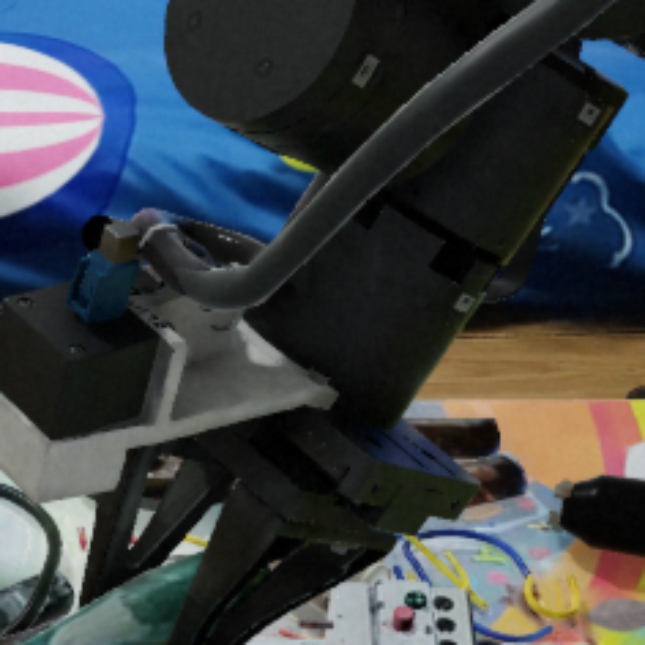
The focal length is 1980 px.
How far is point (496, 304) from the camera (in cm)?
140.2
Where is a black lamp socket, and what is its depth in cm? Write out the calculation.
Pixel: (591, 517)
Edges: (613, 551), (630, 478)
Size in the image = sqrt((630 - 613)**2 + (551 - 478)**2) = 75 px
Real size ~ 3.0 cm
Distance = focal length * real size / size in the image = 1980 * 3.0 / 75 = 79.2 cm
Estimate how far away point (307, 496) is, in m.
0.526
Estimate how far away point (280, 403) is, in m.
0.515
